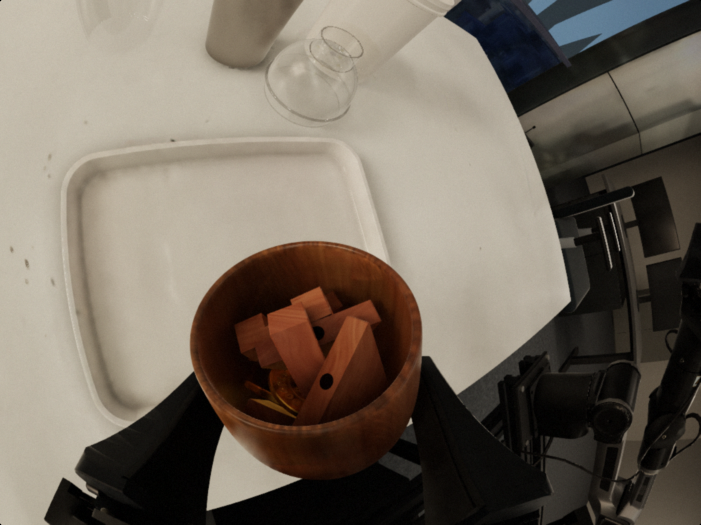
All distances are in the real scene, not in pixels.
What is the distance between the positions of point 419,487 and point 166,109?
46.4 cm

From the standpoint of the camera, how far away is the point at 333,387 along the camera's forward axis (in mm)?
83

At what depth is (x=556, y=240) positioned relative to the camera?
0.536m

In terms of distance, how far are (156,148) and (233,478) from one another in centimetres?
23.1

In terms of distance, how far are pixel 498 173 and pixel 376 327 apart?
0.423 m

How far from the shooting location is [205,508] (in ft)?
0.247

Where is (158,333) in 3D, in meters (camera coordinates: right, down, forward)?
(-0.120, 0.045, 0.158)

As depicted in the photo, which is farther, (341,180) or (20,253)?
(341,180)

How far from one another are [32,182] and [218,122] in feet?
0.511

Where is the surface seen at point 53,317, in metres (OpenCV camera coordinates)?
(-0.187, 0.035, 0.121)

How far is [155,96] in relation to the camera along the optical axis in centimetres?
18.0

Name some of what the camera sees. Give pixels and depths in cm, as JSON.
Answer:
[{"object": "clear dome cap", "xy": [309, 69], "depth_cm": 20.0}, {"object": "notched wooden stick", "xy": [296, 329], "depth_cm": 8.3}]

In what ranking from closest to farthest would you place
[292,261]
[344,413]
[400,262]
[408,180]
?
1. [344,413]
2. [292,261]
3. [400,262]
4. [408,180]

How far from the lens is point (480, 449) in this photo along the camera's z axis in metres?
0.065

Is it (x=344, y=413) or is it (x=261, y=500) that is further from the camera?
(x=261, y=500)

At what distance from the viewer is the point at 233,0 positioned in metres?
0.148

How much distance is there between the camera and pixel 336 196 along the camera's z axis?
0.250 meters

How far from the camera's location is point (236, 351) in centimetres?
11.2
